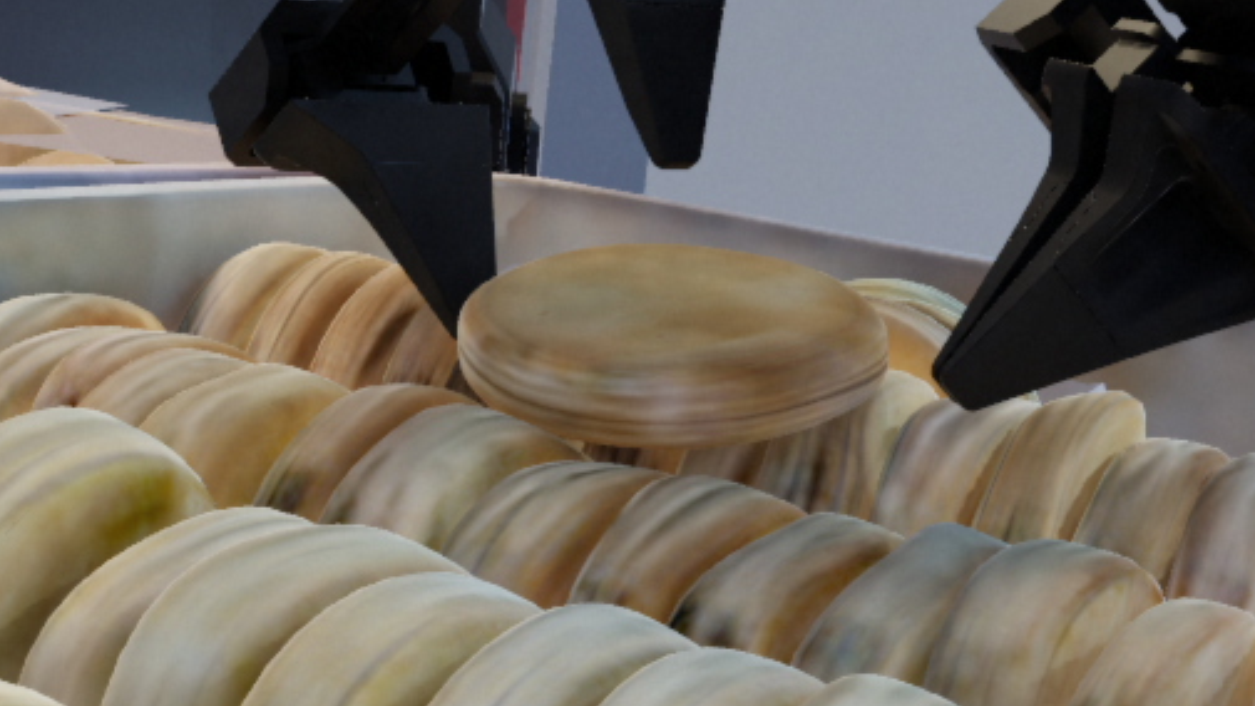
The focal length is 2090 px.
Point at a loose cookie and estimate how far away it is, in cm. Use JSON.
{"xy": [672, 379], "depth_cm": 45.4}
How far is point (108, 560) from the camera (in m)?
0.367
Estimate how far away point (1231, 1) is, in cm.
43.5
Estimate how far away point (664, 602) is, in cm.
40.2
